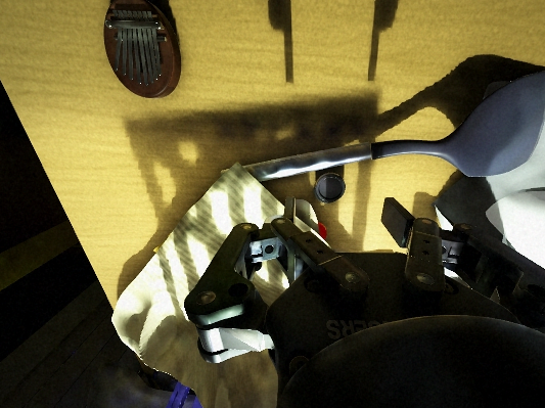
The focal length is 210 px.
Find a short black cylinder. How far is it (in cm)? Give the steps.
Pixel: (328, 184)
Opposite edges: (315, 187), (345, 187)
Size in the image = 345 − 315 = 30 px
Actual size ≈ 3.2 cm
Depth = focal length × actual size ÷ size in the image = 210 × 3.2 ÷ 30 = 22.4 cm
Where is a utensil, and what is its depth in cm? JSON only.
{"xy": [519, 117], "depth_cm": 19.2}
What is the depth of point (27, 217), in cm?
112.1
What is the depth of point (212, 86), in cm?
19.7
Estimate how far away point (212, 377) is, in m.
0.256
